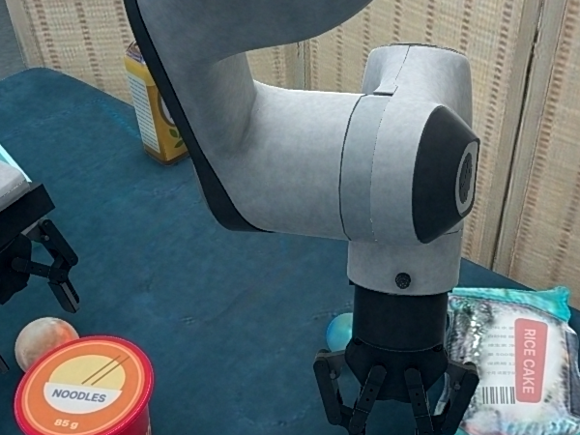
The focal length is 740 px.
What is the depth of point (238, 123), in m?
0.434
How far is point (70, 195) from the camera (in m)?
0.988
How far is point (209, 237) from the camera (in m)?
0.916
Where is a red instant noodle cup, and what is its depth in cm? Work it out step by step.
Pixel: (86, 393)
Endpoints: (17, 421), (149, 420)
Apparent size = sqrt((149 - 17)^2 + (421 - 420)^2) = 132 px
Physical size: about 10.4 cm
Depth = focal length * physical size / apparent size = 740 * 10.4 / 132 = 58.3 cm
